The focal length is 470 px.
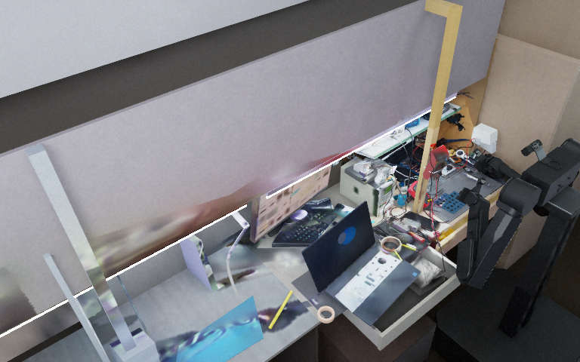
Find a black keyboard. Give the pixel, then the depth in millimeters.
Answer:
(310, 226), 2326 millimeters

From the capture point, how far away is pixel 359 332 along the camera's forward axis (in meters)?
2.358

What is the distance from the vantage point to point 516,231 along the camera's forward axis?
2.761 m

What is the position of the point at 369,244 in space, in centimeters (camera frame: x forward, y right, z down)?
(219.5, 37.3, 29.9)

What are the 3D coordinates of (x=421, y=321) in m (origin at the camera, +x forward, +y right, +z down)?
(2.389, 0.672, 0.719)

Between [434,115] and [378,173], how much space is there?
0.415 meters

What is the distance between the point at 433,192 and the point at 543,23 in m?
0.951

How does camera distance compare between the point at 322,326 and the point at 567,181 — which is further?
the point at 322,326

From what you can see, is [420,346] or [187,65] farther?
[420,346]

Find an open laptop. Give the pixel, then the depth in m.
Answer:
(365, 280), 2.058 m

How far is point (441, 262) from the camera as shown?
2193 mm

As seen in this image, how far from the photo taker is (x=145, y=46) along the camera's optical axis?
5.019ft

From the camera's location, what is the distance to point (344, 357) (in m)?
2.276

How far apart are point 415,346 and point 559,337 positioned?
741 mm

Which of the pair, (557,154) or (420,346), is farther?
(420,346)

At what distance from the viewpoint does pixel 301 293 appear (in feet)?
6.707

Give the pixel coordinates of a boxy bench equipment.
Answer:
[381,174]

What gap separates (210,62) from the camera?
1.456m

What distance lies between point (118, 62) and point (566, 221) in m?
1.767

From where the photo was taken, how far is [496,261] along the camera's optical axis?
184.7cm
